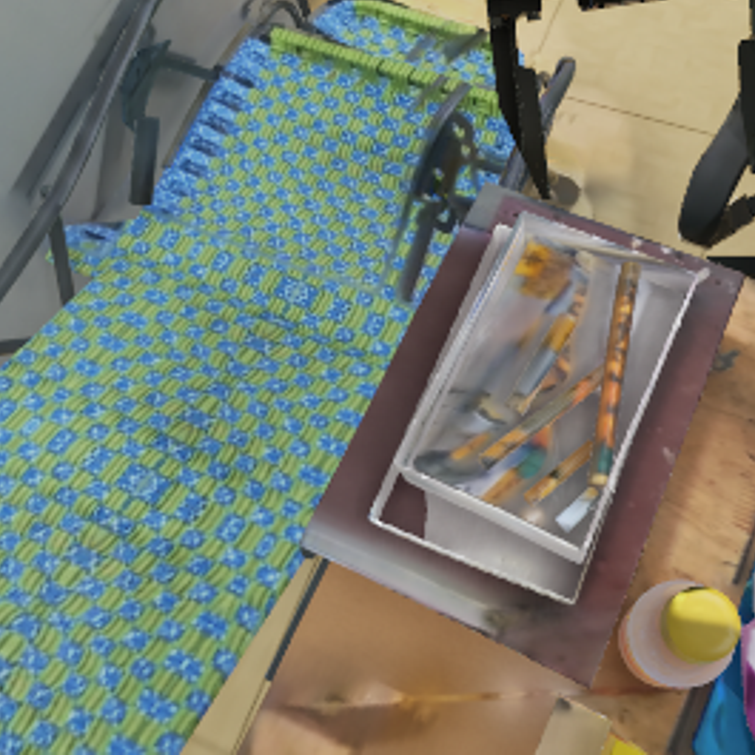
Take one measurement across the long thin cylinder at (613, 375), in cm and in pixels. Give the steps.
Actual size ≈ 12.9 cm
Endpoints: (597, 489), (630, 262)
Apparent size = √((630 − 597)² + (489 − 262)²) = 229 px
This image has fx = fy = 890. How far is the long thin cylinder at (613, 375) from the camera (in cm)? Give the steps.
Distance from the camera = focal length × actual size ÷ apparent size = 890 × 12.9 ÷ 229 = 50.1 cm
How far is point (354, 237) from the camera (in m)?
1.190
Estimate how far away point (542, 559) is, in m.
0.479
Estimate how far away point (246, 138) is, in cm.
129.0
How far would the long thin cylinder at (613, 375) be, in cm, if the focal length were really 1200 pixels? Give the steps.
Distance from the camera = focal length × actual size ÷ apparent size = 1200 × 12.9 ÷ 229 = 67.6 cm
